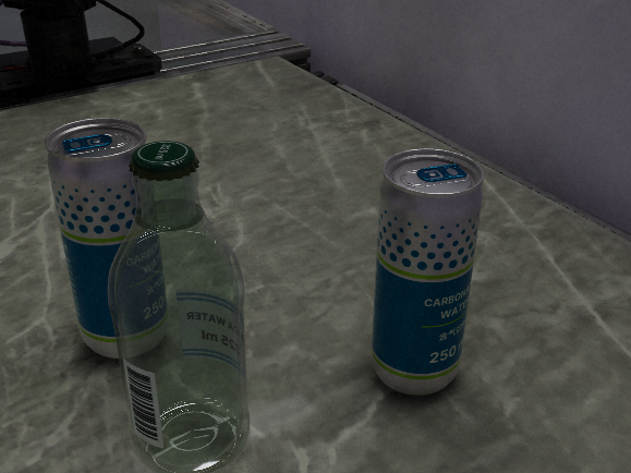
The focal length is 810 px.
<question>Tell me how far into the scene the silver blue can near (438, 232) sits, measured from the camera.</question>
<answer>400 mm</answer>
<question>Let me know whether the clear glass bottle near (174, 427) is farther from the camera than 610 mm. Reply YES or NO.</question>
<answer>NO</answer>
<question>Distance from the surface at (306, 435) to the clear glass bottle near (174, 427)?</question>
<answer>82 mm</answer>
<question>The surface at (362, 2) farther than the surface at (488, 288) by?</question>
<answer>324 mm</answer>
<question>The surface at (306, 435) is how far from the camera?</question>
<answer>435 mm</answer>
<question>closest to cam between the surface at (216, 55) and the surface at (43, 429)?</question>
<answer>The surface at (43, 429)</answer>
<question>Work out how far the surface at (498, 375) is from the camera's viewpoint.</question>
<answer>477 mm</answer>
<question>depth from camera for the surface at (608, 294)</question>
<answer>549 mm</answer>
